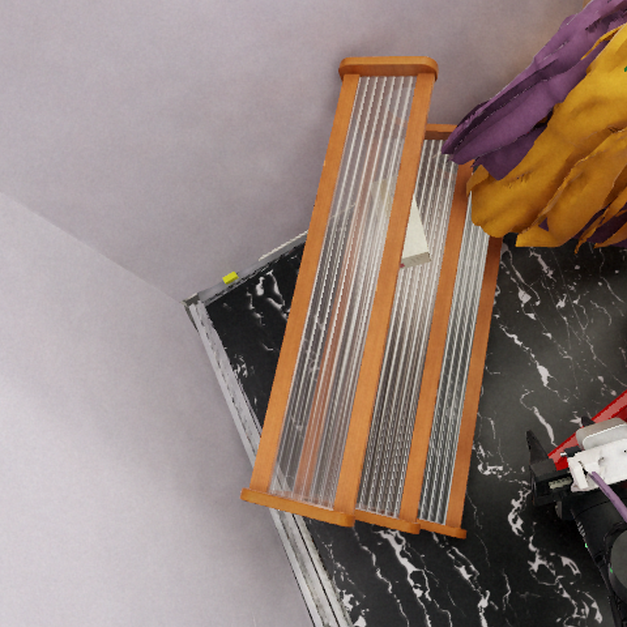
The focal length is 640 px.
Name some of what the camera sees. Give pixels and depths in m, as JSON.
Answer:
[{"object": "wooden shelf rack", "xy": [382, 452], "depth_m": 0.735}, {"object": "purple garment", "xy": [550, 68], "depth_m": 0.572}]

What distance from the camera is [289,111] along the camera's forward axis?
0.77m

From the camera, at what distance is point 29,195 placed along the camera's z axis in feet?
2.28

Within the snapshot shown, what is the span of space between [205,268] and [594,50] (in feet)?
2.06

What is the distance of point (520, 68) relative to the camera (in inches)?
36.11

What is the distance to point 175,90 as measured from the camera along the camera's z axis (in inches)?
26.01

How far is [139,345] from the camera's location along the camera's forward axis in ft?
2.69

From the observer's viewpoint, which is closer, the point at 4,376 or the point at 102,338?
the point at 4,376

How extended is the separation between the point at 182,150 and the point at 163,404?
1.031 feet

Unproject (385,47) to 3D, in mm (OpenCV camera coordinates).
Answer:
(85, -314, 752)

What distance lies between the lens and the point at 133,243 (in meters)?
0.86

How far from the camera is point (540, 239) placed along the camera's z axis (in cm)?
76.6

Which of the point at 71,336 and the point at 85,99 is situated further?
the point at 71,336

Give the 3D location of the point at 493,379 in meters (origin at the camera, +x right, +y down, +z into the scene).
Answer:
(0.241, 0.089, 0.874)

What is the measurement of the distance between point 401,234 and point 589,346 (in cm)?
35.8

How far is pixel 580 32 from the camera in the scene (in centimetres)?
53.9

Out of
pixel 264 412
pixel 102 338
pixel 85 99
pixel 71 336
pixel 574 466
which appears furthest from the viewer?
pixel 264 412

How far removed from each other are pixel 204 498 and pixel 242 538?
88 mm
